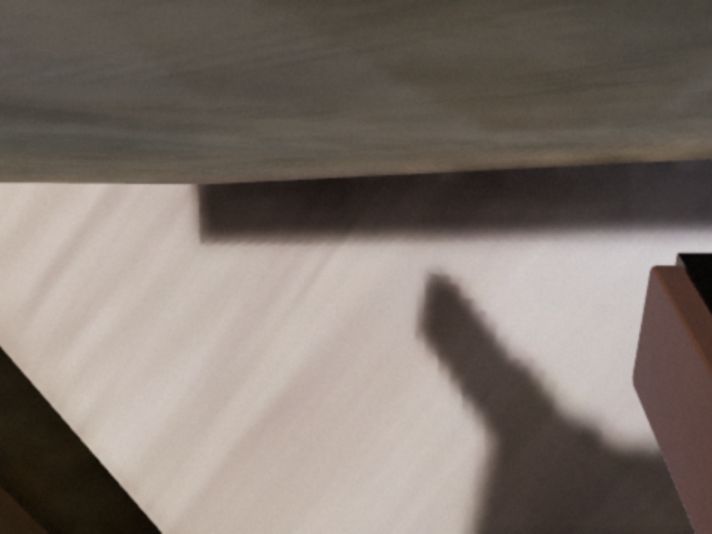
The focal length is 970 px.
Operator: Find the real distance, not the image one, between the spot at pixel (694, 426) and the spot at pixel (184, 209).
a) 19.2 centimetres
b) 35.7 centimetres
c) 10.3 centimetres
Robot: a
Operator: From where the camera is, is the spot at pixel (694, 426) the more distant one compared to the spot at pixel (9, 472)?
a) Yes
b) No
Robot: b
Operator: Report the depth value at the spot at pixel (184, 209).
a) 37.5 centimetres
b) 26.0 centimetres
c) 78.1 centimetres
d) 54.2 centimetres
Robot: b
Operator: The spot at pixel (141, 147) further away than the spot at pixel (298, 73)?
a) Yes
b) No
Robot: a
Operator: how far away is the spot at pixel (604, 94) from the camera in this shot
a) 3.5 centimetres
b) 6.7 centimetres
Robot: b
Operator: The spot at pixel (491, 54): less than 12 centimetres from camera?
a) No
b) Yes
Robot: b
